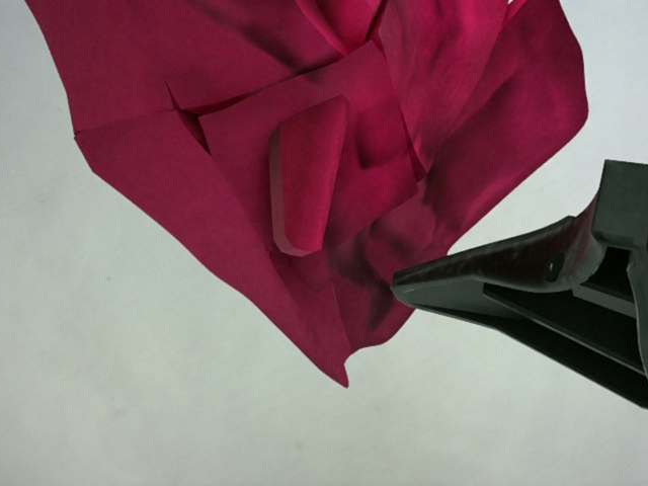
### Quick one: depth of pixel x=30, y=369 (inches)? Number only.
41.8

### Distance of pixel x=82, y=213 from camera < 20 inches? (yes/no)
No

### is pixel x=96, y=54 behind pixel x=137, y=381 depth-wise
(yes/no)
No

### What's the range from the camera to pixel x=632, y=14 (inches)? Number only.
44.5

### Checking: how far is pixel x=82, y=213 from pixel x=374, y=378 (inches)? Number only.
5.2

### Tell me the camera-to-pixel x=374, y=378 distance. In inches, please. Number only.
41.6

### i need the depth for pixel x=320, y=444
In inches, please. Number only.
41.2

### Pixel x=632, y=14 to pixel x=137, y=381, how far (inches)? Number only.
9.8

